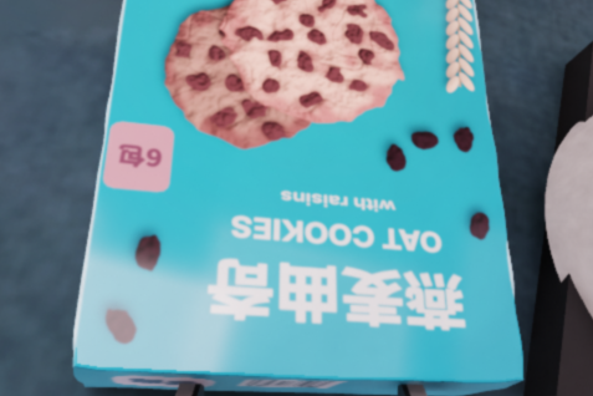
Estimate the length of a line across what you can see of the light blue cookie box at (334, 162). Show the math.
True size ≈ 13.2 cm
Edge pixels: (100, 155), (497, 167)
Size in pixels = √((497 − 100)² + (167 − 155)²) = 397 px
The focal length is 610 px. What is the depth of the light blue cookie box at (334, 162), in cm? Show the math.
Depth = focal length × true size / size in pixels = 610 × 13.2 / 397 = 20.3 cm
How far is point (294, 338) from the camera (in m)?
0.175
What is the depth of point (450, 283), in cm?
19.2
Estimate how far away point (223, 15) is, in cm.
21.3
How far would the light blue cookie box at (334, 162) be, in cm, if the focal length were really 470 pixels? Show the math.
Depth = focal length × true size / size in pixels = 470 × 13.2 / 397 = 15.6 cm
